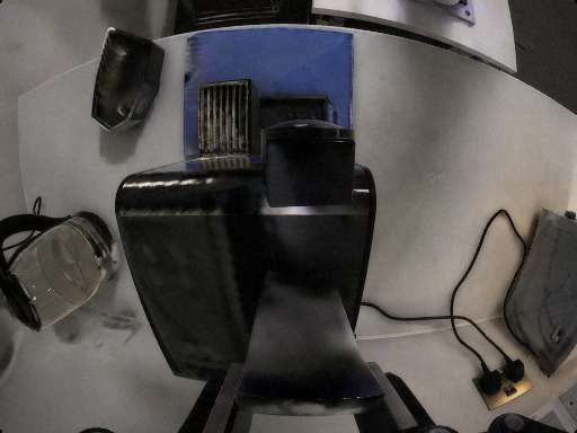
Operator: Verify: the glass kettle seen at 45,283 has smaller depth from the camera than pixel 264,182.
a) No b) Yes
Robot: a)
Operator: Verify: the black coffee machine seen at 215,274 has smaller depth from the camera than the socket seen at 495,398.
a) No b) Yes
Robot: b)
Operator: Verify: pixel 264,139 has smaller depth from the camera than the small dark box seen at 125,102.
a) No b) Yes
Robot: b)
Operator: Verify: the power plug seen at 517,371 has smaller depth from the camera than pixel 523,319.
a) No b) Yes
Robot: b)
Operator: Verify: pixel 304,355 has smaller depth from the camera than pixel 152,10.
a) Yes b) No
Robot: a)
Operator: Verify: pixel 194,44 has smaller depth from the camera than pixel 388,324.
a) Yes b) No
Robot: a)
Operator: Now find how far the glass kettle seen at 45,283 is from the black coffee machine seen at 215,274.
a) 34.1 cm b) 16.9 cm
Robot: a)
